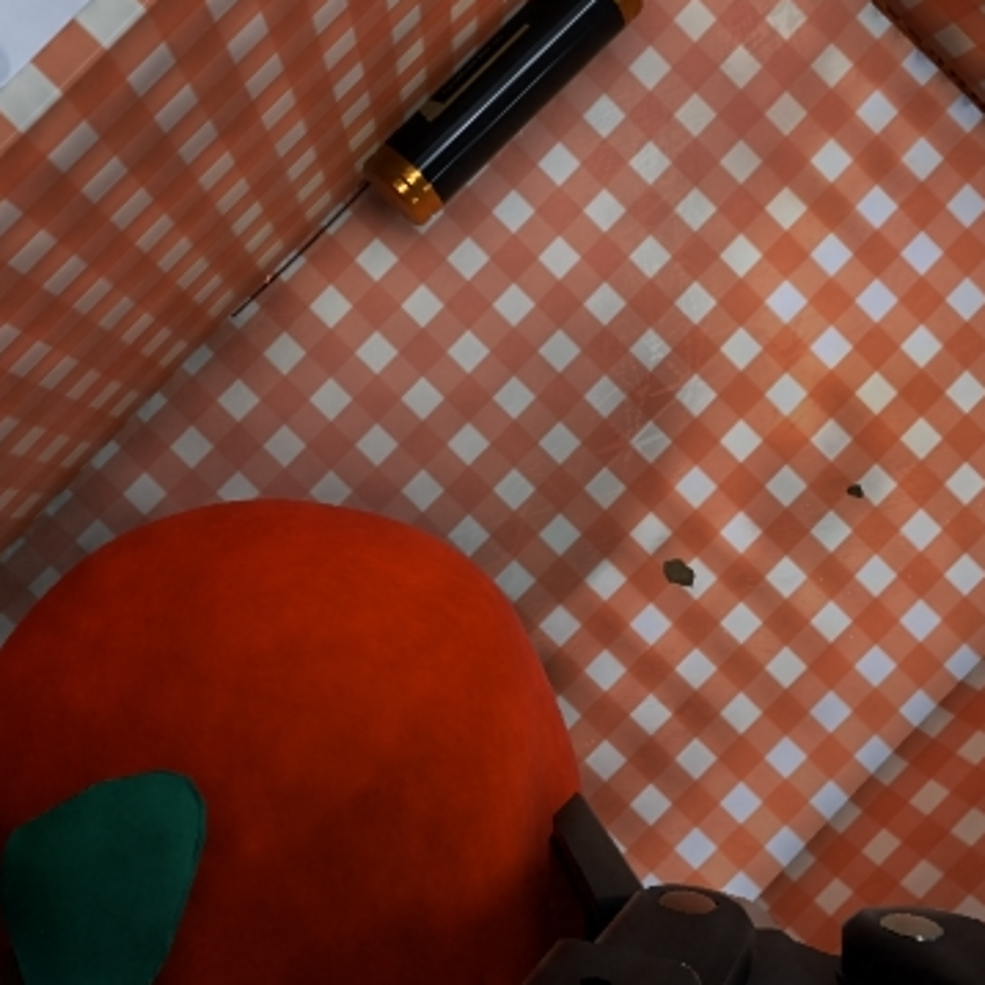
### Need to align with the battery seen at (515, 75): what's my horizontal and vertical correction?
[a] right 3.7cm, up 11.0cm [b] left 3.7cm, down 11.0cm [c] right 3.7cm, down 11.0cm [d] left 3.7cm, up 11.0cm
[a]

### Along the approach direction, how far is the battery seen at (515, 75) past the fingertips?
1.8cm

